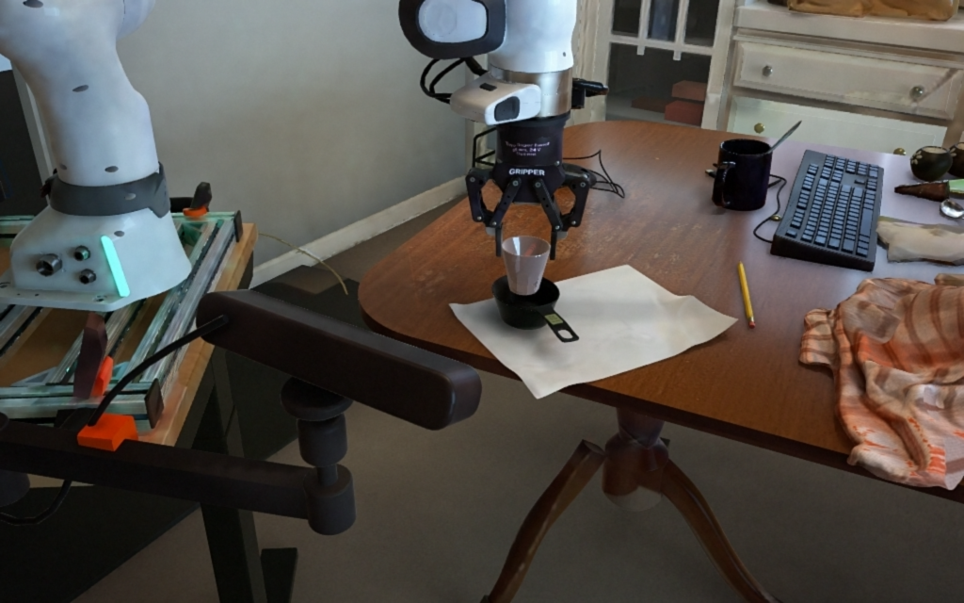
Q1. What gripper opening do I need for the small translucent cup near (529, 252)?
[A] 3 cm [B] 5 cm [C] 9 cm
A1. B

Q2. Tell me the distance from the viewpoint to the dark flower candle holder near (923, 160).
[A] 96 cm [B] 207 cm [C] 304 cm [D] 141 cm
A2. D

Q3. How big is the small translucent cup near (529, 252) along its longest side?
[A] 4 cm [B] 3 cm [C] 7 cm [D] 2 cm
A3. C

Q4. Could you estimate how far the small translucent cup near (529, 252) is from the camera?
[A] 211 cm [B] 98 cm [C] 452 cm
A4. B

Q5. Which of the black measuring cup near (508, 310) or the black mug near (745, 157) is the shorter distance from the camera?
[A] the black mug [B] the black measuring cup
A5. B

